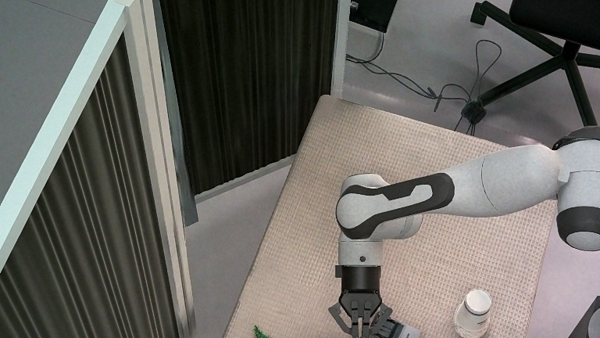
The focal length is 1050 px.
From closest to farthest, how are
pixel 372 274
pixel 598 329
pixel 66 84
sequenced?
pixel 66 84 < pixel 372 274 < pixel 598 329

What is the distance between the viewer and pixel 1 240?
1170 mm

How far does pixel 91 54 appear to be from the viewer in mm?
1301

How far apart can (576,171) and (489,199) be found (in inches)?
5.93

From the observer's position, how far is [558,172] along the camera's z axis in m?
1.738

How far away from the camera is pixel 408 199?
72.48 inches

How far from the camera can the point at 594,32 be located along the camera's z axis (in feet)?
9.682

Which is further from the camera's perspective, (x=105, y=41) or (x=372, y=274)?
(x=372, y=274)

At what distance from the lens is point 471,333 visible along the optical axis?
2.216 meters

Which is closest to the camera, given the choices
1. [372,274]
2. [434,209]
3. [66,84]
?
[66,84]

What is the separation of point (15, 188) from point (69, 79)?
0.520 feet

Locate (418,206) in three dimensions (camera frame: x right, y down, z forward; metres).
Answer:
(0.206, 0.065, 1.829)

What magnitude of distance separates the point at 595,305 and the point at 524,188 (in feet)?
2.218

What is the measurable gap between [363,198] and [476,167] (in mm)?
221

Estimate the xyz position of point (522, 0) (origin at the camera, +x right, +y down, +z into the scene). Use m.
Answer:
(0.634, -0.480, 2.997)

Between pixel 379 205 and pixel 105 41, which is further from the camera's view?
pixel 379 205

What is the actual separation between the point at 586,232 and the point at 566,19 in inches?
55.32

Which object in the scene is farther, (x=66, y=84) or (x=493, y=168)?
(x=493, y=168)

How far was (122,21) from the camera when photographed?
1.346 m

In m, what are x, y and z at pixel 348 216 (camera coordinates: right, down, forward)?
(0.087, 0.086, 1.910)

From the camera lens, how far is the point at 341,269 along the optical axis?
2.053 metres

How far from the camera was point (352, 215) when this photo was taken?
1904 mm

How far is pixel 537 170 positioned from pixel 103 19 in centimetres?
77.2
